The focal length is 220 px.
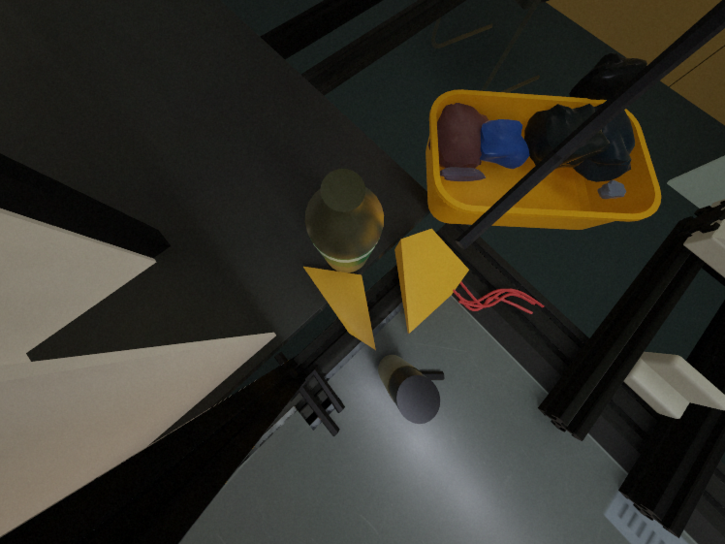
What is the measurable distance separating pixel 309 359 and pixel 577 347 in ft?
1.107

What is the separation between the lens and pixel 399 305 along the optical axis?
0.281 metres

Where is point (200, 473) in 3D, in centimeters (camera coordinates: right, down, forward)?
(-6.1, 7.7, 8.3)

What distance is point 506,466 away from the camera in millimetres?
243

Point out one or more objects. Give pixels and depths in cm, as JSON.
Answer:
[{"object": "bottle", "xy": [358, 223], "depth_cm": 13.7}, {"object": "small jar", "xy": [392, 369], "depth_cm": 19.9}]

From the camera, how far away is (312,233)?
15.4cm

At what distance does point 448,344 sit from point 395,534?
19.7cm

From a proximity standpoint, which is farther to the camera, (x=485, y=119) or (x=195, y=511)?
(x=485, y=119)

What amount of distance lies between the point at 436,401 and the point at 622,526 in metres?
0.293

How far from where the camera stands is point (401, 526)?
22.7 cm

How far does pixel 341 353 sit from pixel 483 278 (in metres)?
0.214

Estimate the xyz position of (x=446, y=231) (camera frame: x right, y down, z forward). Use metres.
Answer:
(0.119, -0.057, 0.310)

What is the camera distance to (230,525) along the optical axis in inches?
8.64

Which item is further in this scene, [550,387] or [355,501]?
[550,387]

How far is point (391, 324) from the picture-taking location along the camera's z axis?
10.67 inches

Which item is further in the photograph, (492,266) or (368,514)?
(492,266)

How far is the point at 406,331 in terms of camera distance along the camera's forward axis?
0.887 ft

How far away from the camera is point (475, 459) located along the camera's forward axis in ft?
0.799
